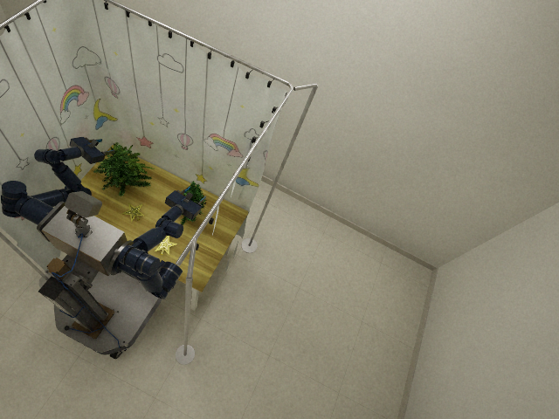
Prompt: the camera and the point at (331,64) less than 1.6 meters apart? Return JSON.
Response: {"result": false}

Prompt: Say the depth of the point at (203,354). In m, please. Return JSON.
Response: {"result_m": 2.73}

Prompt: For this image, is the point at (211,391) less than 5.5 meters away from the camera? Return JSON.
Response: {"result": true}

Prompt: Which has the lower depth value, the point at (441,44) or the point at (338,379)? Return JSON.
Response: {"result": "point at (441,44)"}

Prompt: Please verify whether the lens is less than 6 meters from the point at (142,394). Return JSON.
Response: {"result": true}

Prompt: The point at (338,379) to the point at (441,44), how far (m)? Return JSON.
Response: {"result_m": 2.41}

